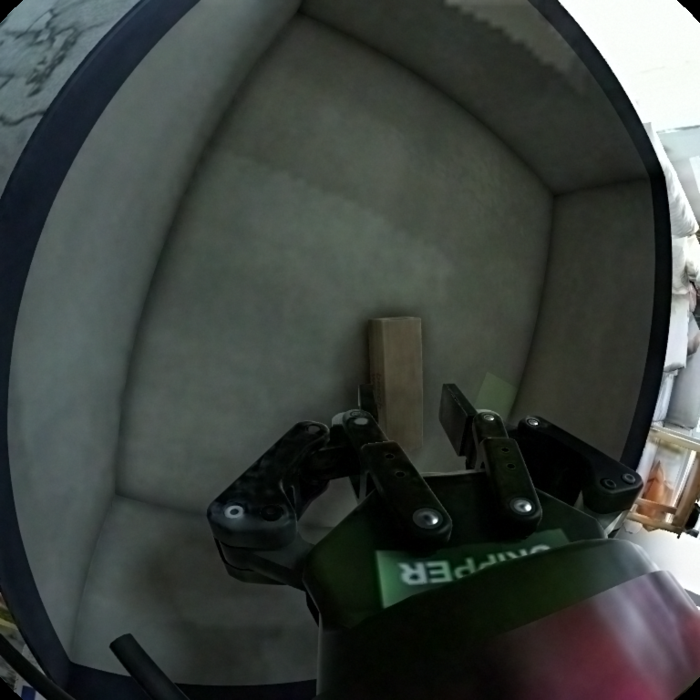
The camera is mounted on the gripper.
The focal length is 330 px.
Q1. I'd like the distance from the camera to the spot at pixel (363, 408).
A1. 137mm.

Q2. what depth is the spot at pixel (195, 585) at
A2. 98mm.

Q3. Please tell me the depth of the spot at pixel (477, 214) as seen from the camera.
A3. 202mm.

